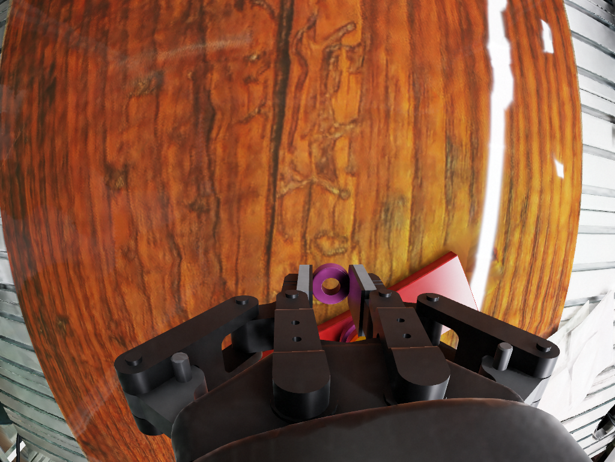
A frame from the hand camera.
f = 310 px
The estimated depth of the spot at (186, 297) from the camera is 24.1 centimeters.
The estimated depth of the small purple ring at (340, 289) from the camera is 15.7 centimeters.
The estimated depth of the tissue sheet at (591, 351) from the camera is 24.1 centimeters.
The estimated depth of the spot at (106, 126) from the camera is 21.3 centimeters.
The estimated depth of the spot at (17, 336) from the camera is 26.0 centimeters.
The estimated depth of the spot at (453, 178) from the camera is 22.1 centimeters.
